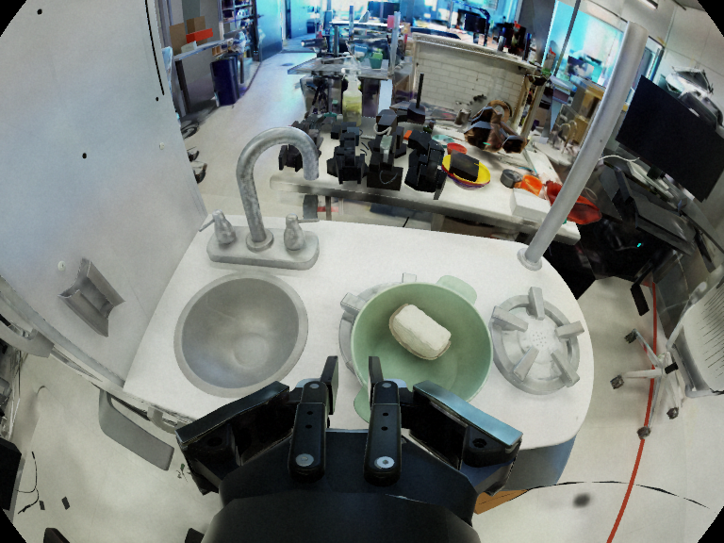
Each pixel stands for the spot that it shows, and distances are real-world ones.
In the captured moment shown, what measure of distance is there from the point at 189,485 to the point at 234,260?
1084mm

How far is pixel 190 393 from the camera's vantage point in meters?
0.258

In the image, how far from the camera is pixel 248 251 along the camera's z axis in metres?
0.366

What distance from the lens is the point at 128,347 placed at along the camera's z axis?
266 mm

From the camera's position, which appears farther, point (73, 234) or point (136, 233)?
point (136, 233)

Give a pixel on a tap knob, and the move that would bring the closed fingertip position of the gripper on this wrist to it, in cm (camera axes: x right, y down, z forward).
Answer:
(219, 217), offset (-17.4, -13.1, 15.7)

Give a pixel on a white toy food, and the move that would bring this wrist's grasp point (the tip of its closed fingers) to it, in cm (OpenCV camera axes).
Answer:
[404,329], offset (4.3, -1.3, 7.1)

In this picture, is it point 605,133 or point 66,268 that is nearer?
point 66,268

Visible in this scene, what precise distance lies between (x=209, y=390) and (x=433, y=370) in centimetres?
22.5

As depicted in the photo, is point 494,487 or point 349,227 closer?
point 494,487

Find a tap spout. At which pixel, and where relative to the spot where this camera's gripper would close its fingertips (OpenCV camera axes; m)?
[312,167], offset (-0.053, -0.185, 0.148)

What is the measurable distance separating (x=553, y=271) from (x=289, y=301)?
383 millimetres

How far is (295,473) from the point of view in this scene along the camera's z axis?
0.074 m

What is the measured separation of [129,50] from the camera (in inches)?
7.10

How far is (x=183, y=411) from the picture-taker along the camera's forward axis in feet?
0.803

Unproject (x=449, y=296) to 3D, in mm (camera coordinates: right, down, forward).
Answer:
(80, 23, 263)

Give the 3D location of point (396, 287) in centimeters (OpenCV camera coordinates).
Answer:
(3.0, 1.4, 26.0)

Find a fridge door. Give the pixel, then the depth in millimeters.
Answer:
(42, 338), 159 millimeters

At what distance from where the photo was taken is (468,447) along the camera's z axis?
88 millimetres

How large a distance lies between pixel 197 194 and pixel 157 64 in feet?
0.679

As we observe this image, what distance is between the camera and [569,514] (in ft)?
2.464
